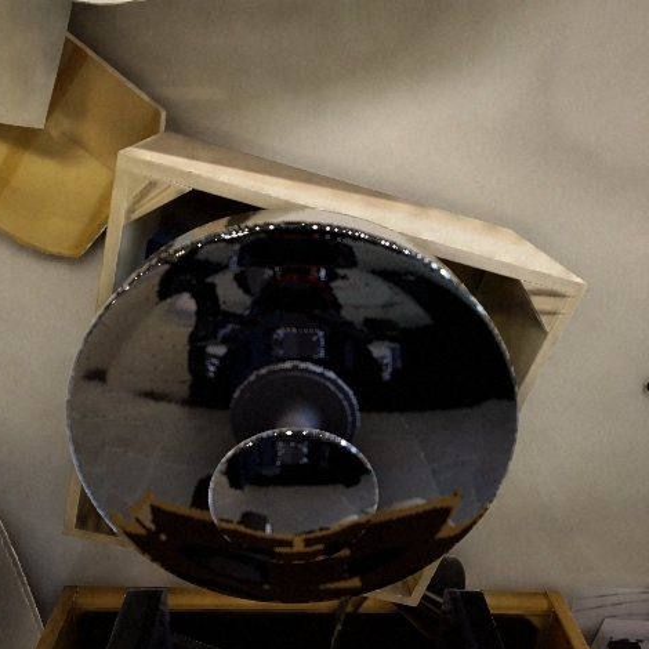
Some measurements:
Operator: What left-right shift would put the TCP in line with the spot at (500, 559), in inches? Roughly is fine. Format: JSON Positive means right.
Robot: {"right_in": 4}
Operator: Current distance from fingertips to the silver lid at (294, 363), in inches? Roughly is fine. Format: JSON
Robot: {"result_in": 2}
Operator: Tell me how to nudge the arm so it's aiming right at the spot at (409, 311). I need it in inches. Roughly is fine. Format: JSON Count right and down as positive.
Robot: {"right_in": 1, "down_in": -2}
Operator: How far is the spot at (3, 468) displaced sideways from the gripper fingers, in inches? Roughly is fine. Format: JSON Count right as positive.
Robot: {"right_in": -5}
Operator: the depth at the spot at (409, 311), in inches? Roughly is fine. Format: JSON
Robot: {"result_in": 6}
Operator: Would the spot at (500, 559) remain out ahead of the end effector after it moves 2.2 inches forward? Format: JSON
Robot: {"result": true}
